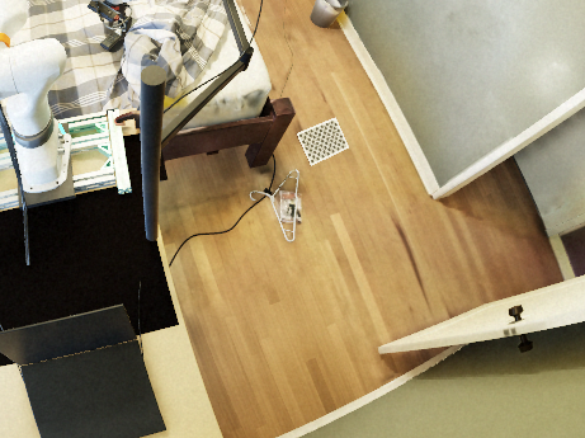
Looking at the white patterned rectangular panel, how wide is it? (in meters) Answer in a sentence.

To fit around the white patterned rectangular panel, the fingers should spread 0.19 metres.

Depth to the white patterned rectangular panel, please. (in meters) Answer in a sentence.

From the viewpoint of this photo, the white patterned rectangular panel is 2.25 metres away.

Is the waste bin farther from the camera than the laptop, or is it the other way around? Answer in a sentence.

Depth comparison of the waste bin and the laptop: the farther is the waste bin.

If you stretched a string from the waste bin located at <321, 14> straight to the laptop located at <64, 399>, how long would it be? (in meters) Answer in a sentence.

Going straight from the waste bin located at <321, 14> to the laptop located at <64, 399> covers 2.66 metres.

